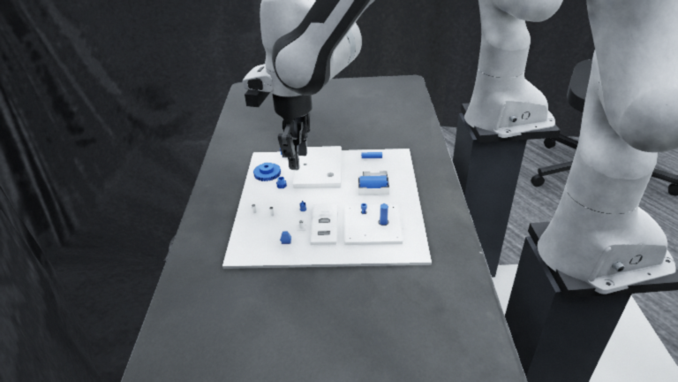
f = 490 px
Depth-wise, point (x=423, y=88) or the large blue gear @ (x=260, y=170): which comes first? the large blue gear @ (x=260, y=170)
Guess how far the thick blue cylinder @ (x=367, y=181) is from the lens. Round it. 105 centimeters
For this image, is the camera closer to point (x=630, y=138) or not, when compared with point (x=327, y=259)? yes
